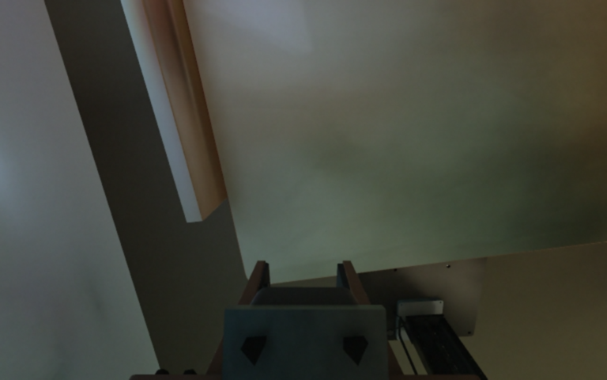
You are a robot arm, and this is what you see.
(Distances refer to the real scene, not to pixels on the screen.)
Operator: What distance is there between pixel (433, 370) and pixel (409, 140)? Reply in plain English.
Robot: Roughly 0.714 m.
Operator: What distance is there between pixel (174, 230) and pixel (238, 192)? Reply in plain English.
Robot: Roughly 1.048 m.
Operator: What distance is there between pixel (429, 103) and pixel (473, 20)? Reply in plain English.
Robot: Roughly 0.118 m.
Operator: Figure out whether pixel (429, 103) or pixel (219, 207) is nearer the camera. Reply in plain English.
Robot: Closer: pixel (429, 103)
